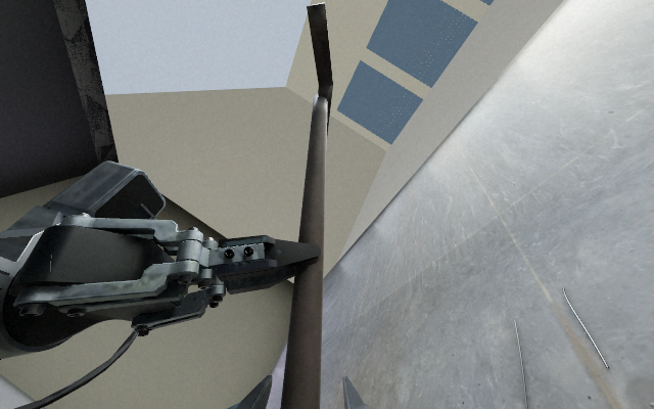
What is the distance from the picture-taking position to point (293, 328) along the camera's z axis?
112 millimetres

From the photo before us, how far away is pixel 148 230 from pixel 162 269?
2.3cm

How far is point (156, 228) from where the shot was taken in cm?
10.4

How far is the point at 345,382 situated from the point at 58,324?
0.482 ft

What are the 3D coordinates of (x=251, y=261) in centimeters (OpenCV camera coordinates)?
(-4.2, 3.1, 11.6)

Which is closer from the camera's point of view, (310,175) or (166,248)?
(166,248)

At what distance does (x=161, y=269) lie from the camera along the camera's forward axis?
3.74 inches

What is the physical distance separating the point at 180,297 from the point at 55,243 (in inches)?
1.98

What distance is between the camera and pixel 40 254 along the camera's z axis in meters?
0.079

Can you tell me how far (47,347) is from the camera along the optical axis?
10.2cm

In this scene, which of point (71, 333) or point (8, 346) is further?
point (71, 333)

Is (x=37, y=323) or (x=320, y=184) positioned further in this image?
(x=320, y=184)

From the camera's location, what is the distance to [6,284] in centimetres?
8.8

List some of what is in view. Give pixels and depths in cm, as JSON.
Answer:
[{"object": "long thin dark rod", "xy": [308, 351], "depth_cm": 10.5}]

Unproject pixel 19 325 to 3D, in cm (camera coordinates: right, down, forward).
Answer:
(-13.1, 5.1, 8.9)

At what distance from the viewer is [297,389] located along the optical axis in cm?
9.6

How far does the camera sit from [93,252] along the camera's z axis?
89mm

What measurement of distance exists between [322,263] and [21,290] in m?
0.124
